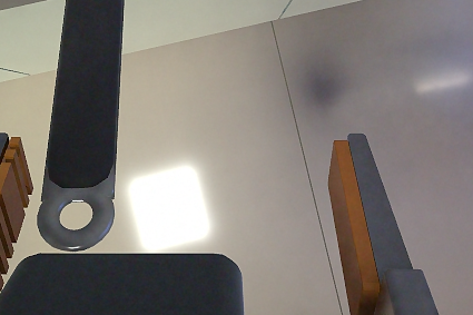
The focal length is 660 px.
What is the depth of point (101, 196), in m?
0.186
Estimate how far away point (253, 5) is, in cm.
81.1
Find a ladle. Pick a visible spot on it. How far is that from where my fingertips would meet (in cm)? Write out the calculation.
Where the fingertips would meet: at (179, 161), depth ~ 14.8 cm
Ladle: at (96, 5), depth ~ 22.6 cm
Forward = object depth - fingertip depth = 22.6 - 14.8 = 7.8 cm
Right of the fingertips ~ -3.4 cm
Down from the fingertips ~ -4.6 cm
Total distance = sqrt(forward**2 + right**2 + down**2) = sqrt(7.8**2 + (-3.4)**2 + (-4.6)**2) = 9.7 cm
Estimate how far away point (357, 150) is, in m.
0.140
